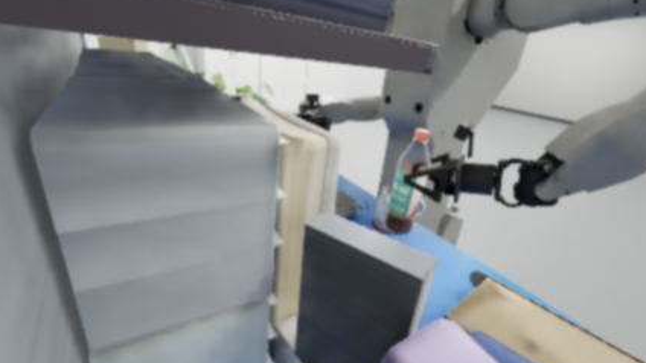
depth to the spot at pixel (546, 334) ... 51.0 cm
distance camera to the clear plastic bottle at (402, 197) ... 64.4 cm
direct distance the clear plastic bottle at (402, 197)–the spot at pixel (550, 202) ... 24.0 cm
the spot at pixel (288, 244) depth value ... 38.5 cm
